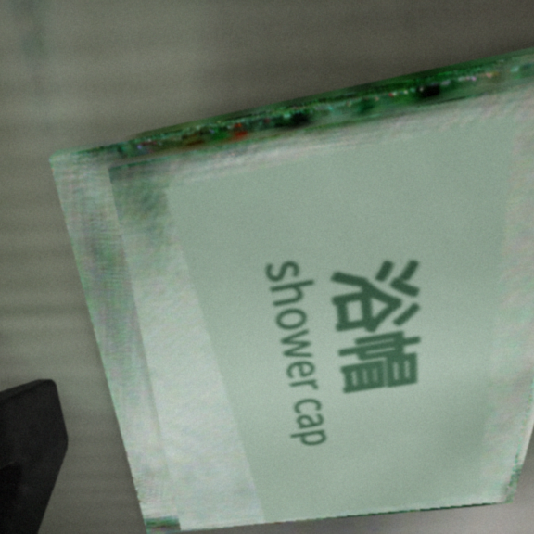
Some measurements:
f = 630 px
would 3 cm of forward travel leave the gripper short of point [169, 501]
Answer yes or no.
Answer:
No
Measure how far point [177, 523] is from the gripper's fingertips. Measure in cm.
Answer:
6
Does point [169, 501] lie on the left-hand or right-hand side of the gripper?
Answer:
left
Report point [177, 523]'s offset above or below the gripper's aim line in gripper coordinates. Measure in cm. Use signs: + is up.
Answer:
-5
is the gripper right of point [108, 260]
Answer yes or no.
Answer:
Yes
